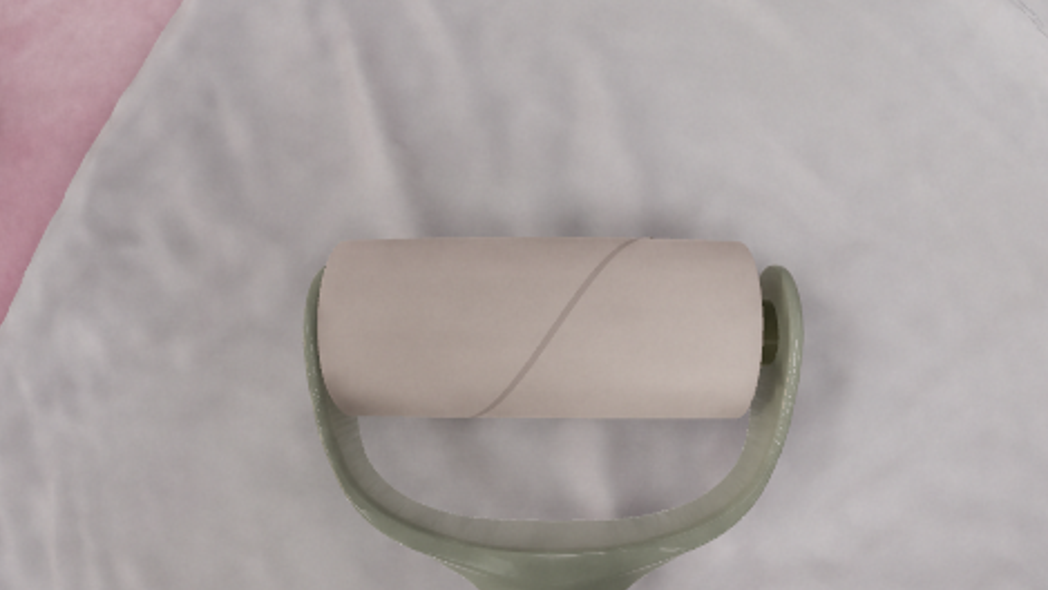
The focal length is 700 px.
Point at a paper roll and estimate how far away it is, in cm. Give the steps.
Pixel: (526, 345)
Edges: (317, 327), (761, 327)
Size in the image = 761 - 317 = 444 px
Actual size: about 9.8 cm
Depth = focal length * actual size / size in the image = 700 * 9.8 / 444 = 15.5 cm
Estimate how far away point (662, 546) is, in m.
0.145
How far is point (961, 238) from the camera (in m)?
0.196
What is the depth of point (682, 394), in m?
0.156
